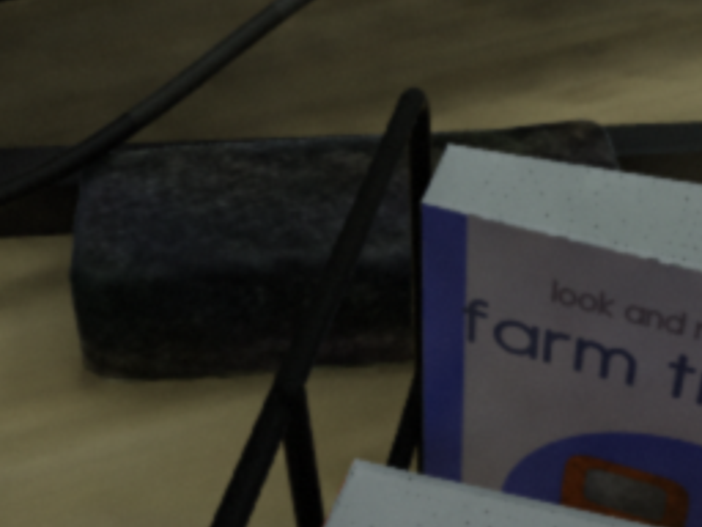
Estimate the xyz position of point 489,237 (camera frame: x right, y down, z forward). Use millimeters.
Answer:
(19, -4, 190)

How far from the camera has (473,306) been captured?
0.201 m

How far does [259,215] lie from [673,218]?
5.24 inches

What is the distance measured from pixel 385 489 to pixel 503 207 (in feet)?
0.177

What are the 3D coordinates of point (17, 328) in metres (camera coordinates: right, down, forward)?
(-0.077, 0.015, 0.322)

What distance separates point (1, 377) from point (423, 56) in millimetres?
162

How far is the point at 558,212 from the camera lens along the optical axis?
0.188m

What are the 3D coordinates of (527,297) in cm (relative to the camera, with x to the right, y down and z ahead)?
(2.5, 0.5, 19.5)

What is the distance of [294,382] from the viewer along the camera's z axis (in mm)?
153

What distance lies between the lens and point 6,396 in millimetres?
306

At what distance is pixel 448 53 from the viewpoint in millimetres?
406

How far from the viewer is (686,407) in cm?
19.7

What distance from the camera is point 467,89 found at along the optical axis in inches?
15.43

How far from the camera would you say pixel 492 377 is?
21.0 centimetres

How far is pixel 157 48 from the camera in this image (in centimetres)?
41.2
